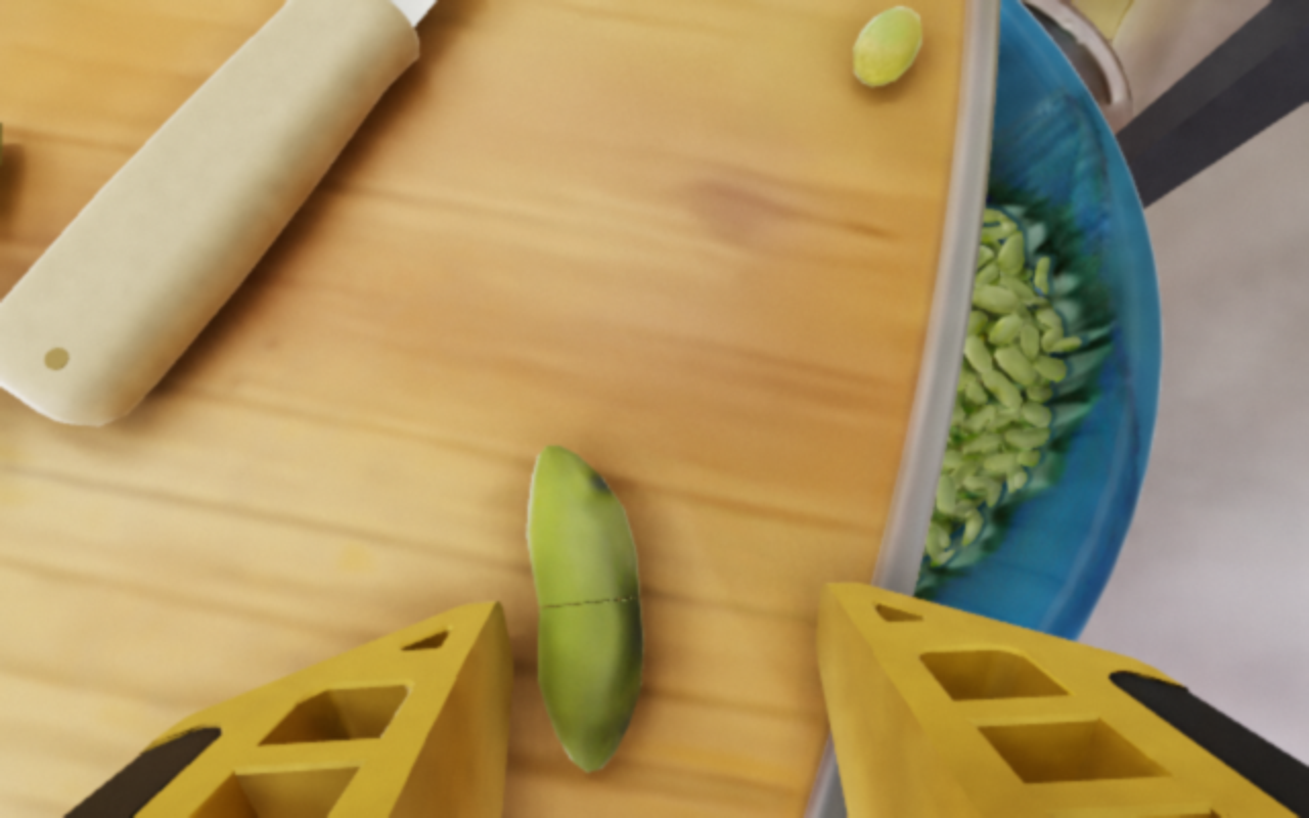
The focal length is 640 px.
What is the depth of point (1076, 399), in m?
0.259
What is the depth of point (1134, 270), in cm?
25.0
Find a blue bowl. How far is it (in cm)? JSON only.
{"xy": [1068, 158], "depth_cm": 26.8}
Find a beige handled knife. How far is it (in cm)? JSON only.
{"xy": [324, 56], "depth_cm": 9.9}
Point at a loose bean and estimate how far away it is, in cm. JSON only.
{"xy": [882, 64], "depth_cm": 11.0}
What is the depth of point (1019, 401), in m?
0.270
